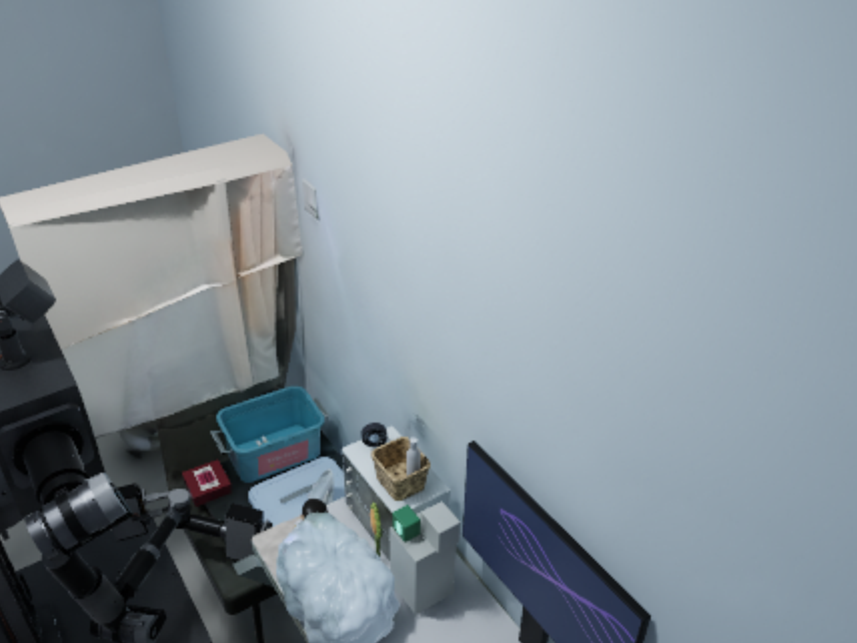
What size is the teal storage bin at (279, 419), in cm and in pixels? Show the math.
Real size: about 31.2 cm
Edge pixels: (220, 451), (328, 415)
Apparent size = sqrt((328 - 220)^2 + (451 - 415)^2) = 114 px
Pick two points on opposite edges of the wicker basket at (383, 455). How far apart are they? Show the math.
Real size: about 12.4 cm
Edge pixels: (389, 442), (415, 494)
Apparent size = sqrt((415 - 389)^2 + (494 - 442)^2) = 58 px
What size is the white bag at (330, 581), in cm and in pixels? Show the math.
Real size: about 27.5 cm
Edge pixels: (292, 532), (376, 640)
Apparent size = sqrt((376 - 292)^2 + (640 - 532)^2) = 137 px
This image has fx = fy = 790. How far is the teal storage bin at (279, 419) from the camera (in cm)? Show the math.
Distance from the camera = focal length * real size / apparent size = 790 * 31.2 / 114 = 216.2 cm
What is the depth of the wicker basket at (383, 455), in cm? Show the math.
Distance from the camera = focal length * real size / apparent size = 790 * 12.4 / 58 = 168.9 cm
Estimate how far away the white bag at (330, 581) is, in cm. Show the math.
Distance from the camera = focal length * real size / apparent size = 790 * 27.5 / 137 = 158.6 cm
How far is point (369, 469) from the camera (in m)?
1.762
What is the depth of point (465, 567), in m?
1.762
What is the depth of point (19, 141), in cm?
277.3
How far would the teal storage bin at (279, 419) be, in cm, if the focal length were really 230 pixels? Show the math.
Distance from the camera = focal length * real size / apparent size = 230 * 31.2 / 114 = 62.9 cm
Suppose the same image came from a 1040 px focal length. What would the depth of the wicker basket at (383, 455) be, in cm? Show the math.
Distance from the camera = focal length * real size / apparent size = 1040 * 12.4 / 58 = 222.3 cm
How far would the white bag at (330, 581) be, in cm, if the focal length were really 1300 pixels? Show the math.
Distance from the camera = focal length * real size / apparent size = 1300 * 27.5 / 137 = 260.9 cm
